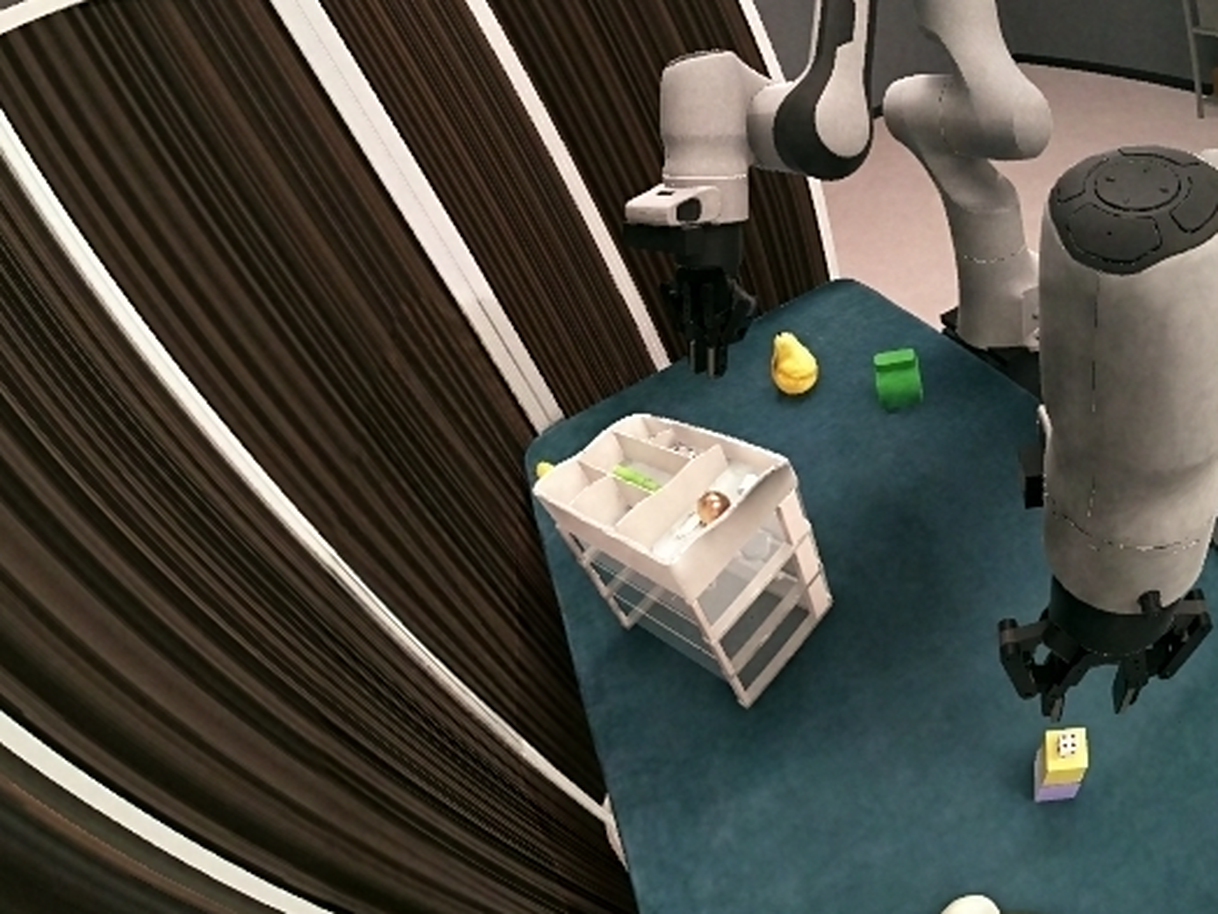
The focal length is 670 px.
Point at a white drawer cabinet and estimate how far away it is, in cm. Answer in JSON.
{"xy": [710, 605], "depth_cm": 56.8}
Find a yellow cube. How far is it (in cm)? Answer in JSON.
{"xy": [1077, 768], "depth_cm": 37.1}
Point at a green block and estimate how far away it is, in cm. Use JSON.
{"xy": [893, 370], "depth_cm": 85.7}
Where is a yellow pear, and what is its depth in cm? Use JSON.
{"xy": [789, 352], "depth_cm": 94.1}
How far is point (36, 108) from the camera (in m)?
0.488
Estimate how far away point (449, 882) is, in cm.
51.5
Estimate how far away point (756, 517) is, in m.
0.561
